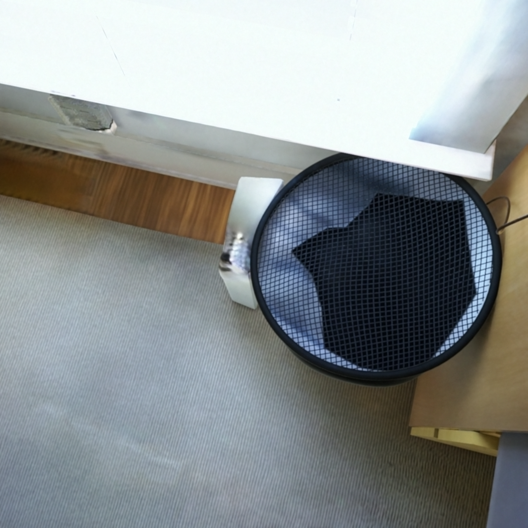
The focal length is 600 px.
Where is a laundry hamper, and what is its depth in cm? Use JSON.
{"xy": [316, 364], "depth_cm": 96.1}
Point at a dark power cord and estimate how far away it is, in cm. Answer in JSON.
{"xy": [498, 232], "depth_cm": 79.2}
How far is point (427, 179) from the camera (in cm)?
103.1
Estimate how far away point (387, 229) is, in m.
1.04
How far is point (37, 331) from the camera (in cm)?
141.9
